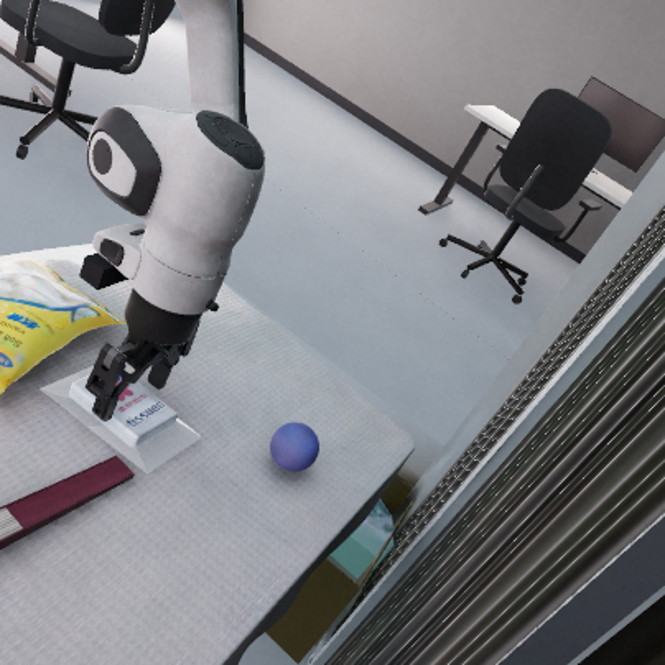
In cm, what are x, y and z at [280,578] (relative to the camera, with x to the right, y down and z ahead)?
(-5.5, 25.9, 67.0)

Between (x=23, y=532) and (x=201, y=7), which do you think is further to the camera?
(x=201, y=7)

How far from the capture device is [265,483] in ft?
2.530

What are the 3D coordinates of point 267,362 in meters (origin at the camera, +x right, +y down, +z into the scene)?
(-0.098, 0.046, 0.966)

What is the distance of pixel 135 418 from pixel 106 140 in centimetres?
30.2

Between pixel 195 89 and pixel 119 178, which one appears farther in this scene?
pixel 195 89

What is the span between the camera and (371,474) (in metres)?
0.870

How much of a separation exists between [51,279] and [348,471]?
457 millimetres

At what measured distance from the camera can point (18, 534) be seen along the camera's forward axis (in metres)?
0.567

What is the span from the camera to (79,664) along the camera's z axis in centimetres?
51.5

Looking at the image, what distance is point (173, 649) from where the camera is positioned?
1.836 feet

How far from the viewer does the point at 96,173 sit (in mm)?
614

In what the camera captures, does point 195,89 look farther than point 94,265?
Yes

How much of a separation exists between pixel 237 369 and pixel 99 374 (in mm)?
287

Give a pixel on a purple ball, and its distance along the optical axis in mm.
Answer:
(292, 453), 766 mm

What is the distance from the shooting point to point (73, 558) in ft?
1.919

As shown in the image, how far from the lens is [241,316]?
1033 millimetres

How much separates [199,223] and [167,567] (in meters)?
0.332
